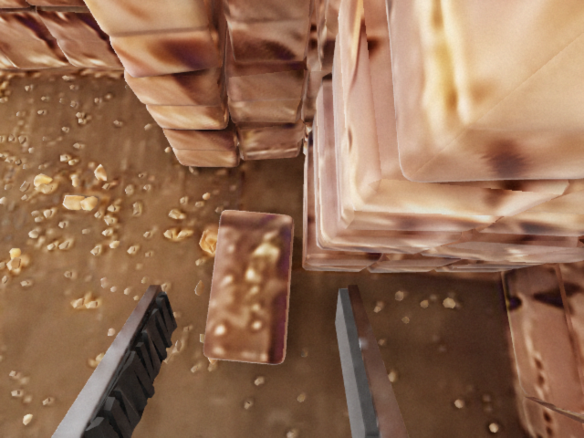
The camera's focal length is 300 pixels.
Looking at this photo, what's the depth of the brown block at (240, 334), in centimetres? I'd estimate 11 cm.
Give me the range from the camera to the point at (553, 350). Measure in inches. It's roughly 5 in from the lens.
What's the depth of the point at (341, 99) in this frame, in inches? 3 in.
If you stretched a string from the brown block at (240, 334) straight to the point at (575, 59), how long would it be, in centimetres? It comes to 11 cm.
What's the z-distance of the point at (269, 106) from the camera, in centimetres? It's about 12 cm away.
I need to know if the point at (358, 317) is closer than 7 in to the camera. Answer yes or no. yes
